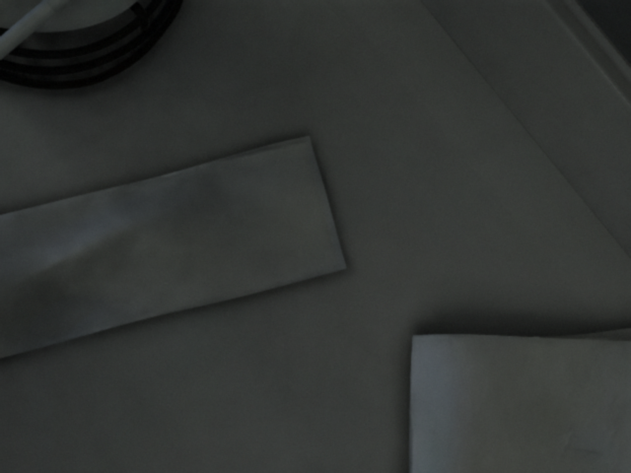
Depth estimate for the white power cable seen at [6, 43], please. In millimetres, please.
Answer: 422 millimetres
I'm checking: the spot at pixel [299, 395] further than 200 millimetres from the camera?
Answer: Yes
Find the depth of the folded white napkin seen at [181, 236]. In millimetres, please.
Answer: 516 millimetres
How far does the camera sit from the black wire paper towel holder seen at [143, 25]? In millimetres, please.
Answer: 516 millimetres
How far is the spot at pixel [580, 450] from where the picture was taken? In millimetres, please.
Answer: 536 millimetres
